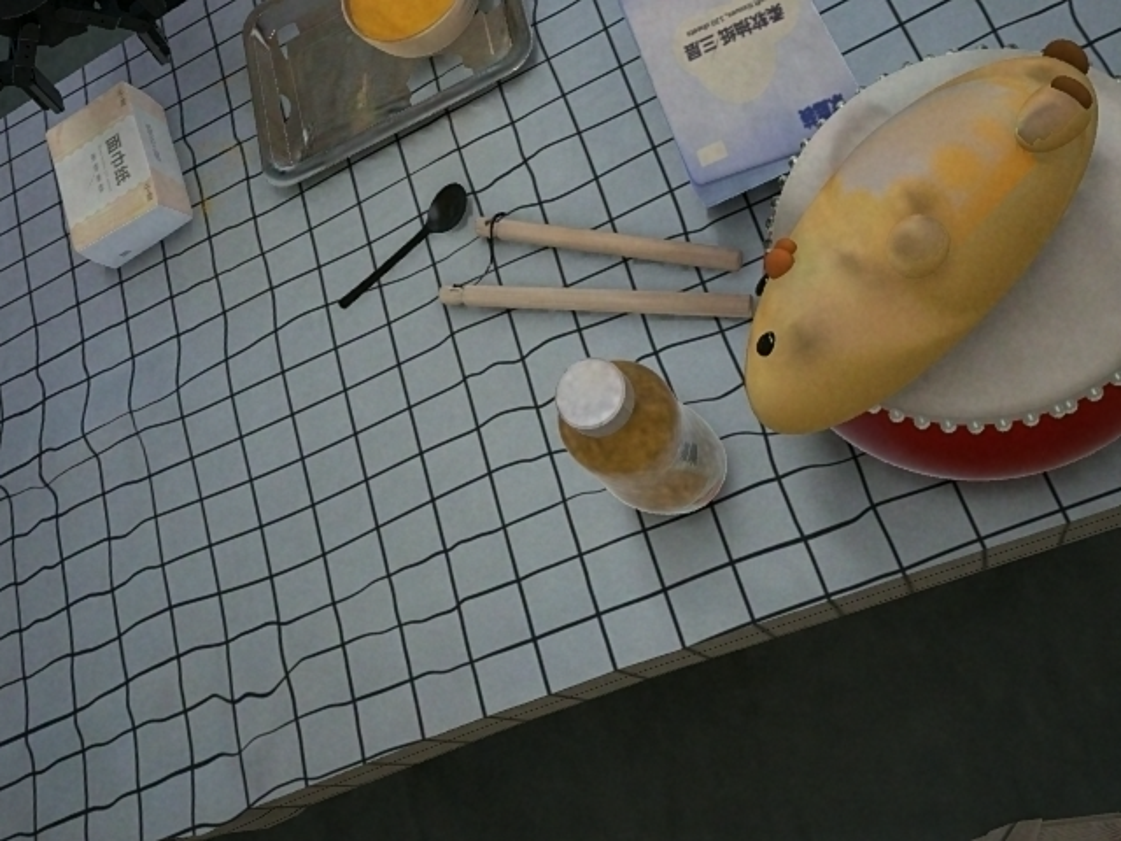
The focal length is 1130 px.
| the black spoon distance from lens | 87.5 centimetres |
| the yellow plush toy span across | 9.8 centimetres |
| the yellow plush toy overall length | 22.9 centimetres |
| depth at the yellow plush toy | 49.4 centimetres |
